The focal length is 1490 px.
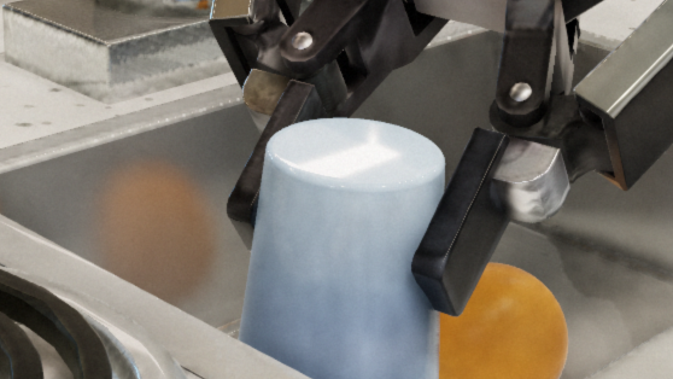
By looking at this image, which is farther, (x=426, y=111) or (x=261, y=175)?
(x=426, y=111)

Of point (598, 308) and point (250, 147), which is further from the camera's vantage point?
point (598, 308)

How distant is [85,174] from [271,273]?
0.094 metres

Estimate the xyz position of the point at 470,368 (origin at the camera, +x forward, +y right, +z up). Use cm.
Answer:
(39.2, 3.5, -4.7)

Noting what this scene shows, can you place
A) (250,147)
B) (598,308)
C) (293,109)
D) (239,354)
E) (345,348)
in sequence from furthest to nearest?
(598,308), (250,147), (293,109), (345,348), (239,354)

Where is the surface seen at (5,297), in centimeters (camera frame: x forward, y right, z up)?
(27.9, -6.2, -2.0)

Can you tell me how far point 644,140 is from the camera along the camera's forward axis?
32.2 cm

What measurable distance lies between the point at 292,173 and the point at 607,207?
8.55 inches

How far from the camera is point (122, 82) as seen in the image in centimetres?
42.5

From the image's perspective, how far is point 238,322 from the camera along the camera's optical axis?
44.1 cm

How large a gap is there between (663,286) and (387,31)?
171 mm

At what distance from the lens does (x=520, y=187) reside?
315 millimetres

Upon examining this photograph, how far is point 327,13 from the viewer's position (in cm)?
34.3

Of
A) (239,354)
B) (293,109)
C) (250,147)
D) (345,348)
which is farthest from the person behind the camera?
(250,147)

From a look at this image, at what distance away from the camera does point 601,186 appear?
49.8 centimetres

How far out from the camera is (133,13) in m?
0.442

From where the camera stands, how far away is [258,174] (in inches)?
12.91

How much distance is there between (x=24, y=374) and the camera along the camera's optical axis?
250 millimetres

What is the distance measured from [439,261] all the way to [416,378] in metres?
0.031

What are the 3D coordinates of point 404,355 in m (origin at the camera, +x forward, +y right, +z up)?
(0.318, 0.015, -0.035)

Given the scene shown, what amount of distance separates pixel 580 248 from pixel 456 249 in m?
0.204

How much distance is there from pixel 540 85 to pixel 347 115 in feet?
0.190

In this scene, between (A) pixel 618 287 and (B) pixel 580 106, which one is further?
(A) pixel 618 287
